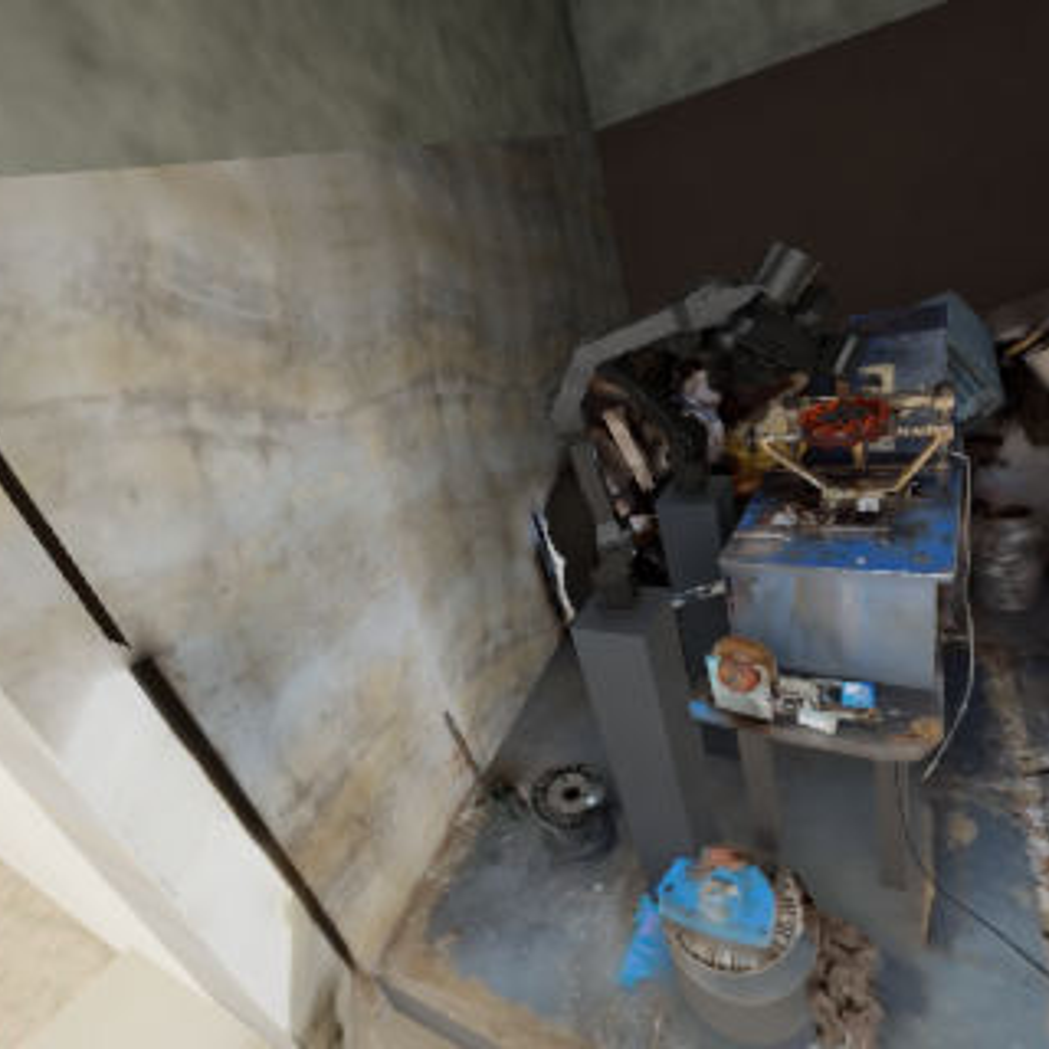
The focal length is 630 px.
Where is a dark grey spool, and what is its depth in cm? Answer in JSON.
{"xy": [581, 837], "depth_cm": 158.7}
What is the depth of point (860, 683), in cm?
114.6
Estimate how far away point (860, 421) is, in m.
0.93
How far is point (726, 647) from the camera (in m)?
1.12
